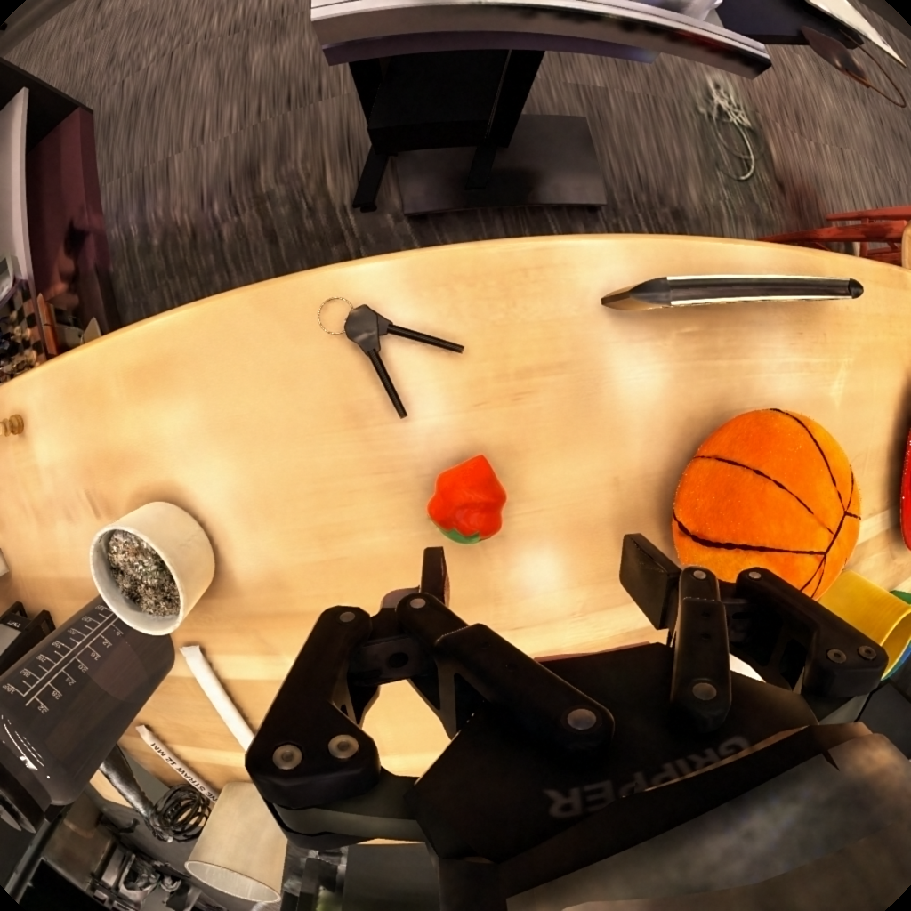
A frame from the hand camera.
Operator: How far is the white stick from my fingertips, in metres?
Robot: About 0.304 m.
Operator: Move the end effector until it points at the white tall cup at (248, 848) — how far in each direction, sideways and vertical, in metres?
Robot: Left 0.223 m / down 0.339 m.
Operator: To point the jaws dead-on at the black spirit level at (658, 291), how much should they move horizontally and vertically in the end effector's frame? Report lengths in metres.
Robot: Right 0.082 m / up 0.116 m.
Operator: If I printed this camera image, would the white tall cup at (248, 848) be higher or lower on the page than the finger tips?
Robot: Lower.
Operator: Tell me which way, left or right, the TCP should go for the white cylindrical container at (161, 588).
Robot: Left.
